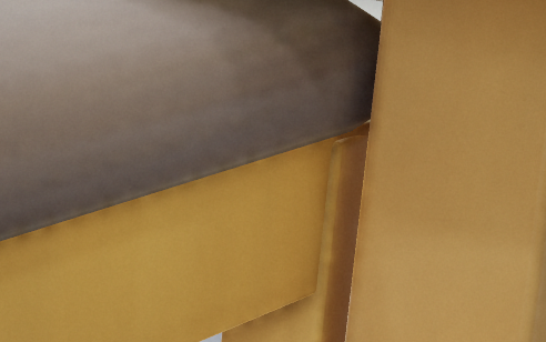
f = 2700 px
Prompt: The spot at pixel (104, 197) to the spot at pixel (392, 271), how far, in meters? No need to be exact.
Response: Around 0.16m.

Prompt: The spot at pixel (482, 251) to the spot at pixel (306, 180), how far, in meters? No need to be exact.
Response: Around 0.06m.

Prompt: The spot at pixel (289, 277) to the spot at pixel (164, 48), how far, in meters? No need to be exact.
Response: Around 0.12m.

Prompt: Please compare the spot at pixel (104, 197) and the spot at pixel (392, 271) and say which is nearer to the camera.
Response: That would be the spot at pixel (104, 197).

